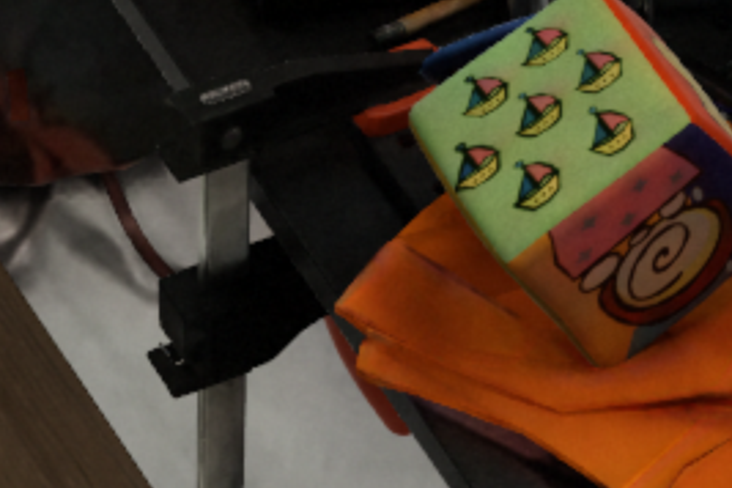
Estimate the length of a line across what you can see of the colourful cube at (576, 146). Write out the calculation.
Real span: about 11.4 cm
Edge pixels: (486, 30), (699, 304)
Span in the image = sqrt((699 - 486)^2 + (304 - 30)^2) = 347 px
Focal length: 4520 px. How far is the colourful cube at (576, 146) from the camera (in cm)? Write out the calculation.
Distance = focal length * real span / span in the image = 4520 * 11.4 / 347 = 148.5 cm
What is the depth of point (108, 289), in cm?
247.9
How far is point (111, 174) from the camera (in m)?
2.522
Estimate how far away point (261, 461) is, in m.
2.405
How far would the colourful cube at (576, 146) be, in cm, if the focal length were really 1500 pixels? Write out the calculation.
Distance = focal length * real span / span in the image = 1500 * 11.4 / 347 = 49.3 cm
